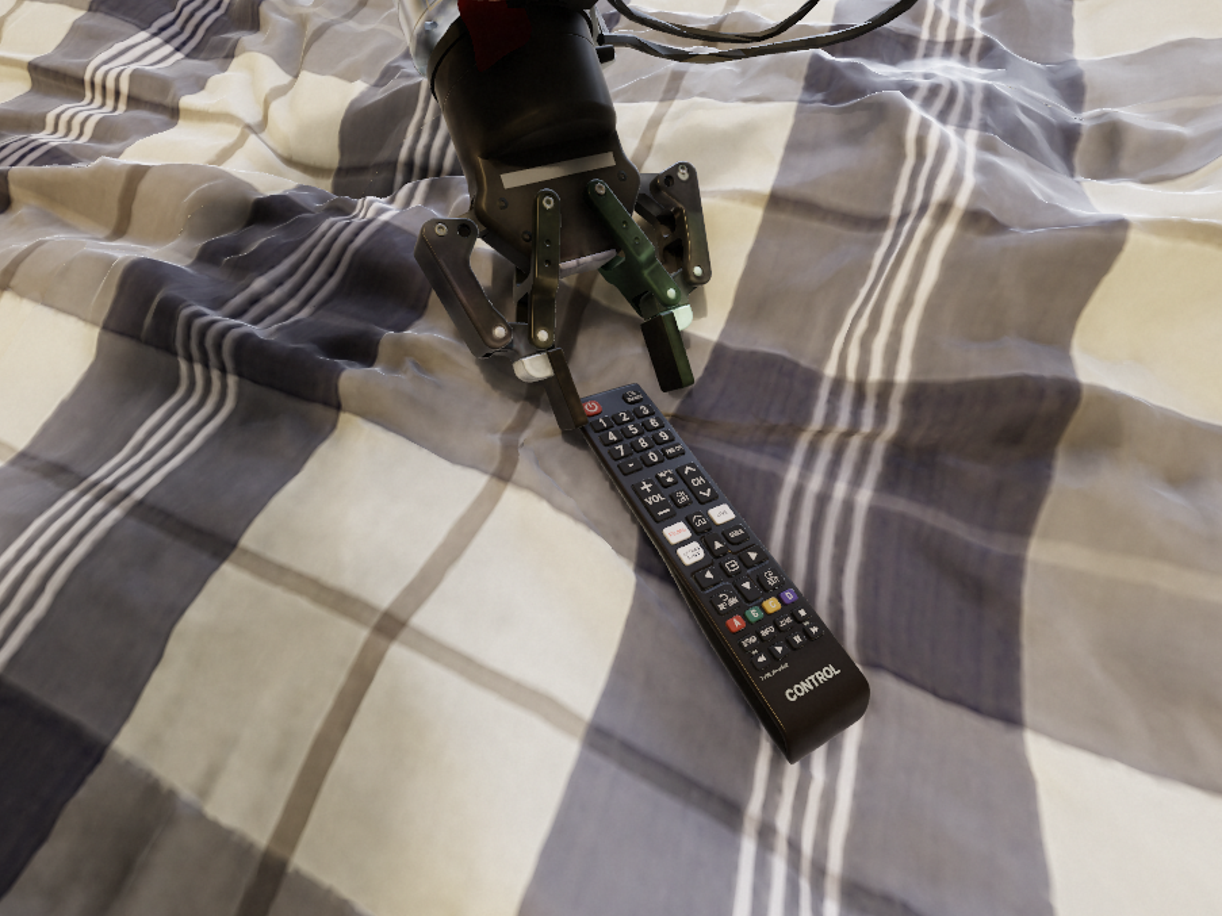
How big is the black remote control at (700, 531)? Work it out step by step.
Physical size ≈ 16.6 cm
Edge pixels: (606, 391), (836, 734)
Apparent size = sqrt((836 - 606)^2 + (734 - 391)^2) = 413 px
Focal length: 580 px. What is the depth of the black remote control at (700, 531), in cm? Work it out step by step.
Depth = focal length * physical size / apparent size = 580 * 16.6 / 413 = 23.3 cm
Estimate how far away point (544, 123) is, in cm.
23.4
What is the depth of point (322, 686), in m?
0.207
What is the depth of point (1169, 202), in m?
0.256
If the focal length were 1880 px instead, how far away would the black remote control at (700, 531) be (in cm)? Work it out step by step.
Depth = focal length * physical size / apparent size = 1880 * 16.6 / 413 = 75.6 cm
